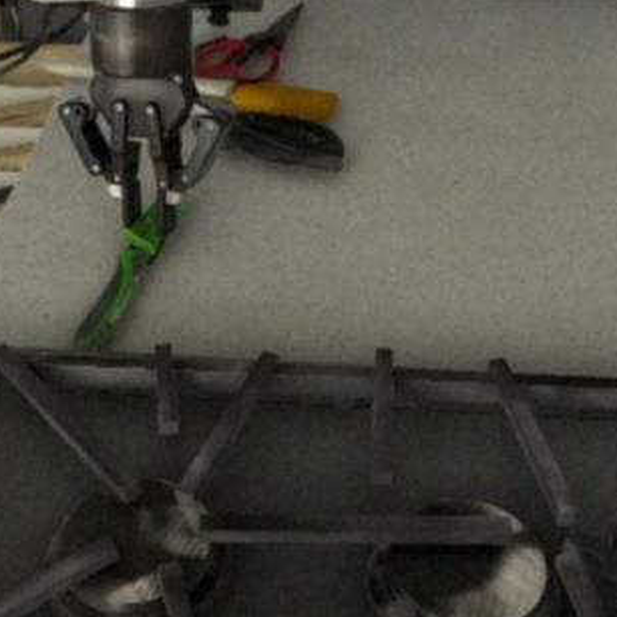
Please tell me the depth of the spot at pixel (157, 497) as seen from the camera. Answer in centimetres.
about 56.3 centimeters
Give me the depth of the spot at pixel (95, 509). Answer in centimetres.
about 55.5 centimeters
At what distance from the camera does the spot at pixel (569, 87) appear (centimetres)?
about 100.7 centimeters
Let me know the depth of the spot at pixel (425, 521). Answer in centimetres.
about 54.0 centimeters
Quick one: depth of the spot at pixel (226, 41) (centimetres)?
about 104.8 centimeters
